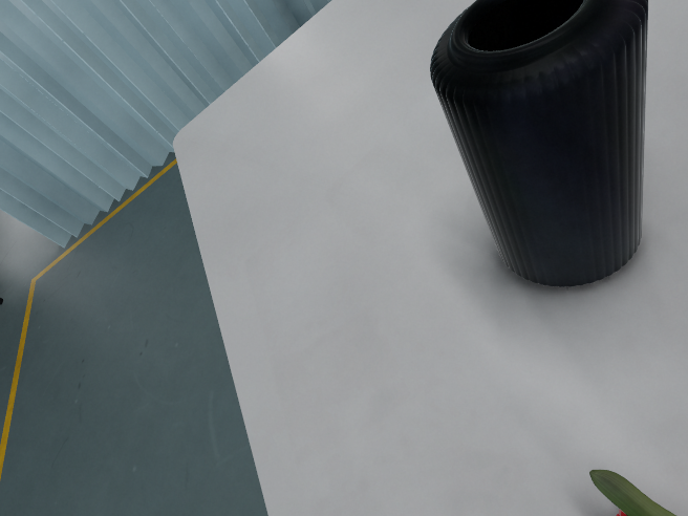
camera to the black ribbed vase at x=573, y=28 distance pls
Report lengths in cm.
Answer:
Approx. 20.3 centimeters
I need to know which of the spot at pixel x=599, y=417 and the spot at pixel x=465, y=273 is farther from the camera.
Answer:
The spot at pixel x=465, y=273
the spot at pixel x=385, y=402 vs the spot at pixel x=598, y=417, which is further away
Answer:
The spot at pixel x=385, y=402
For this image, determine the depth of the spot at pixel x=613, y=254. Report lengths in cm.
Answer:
Approx. 31.8 centimeters
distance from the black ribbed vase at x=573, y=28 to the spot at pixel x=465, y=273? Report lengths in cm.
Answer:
Approx. 21.8 centimeters
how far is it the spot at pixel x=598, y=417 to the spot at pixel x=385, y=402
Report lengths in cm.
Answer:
Approx. 13.9 centimeters
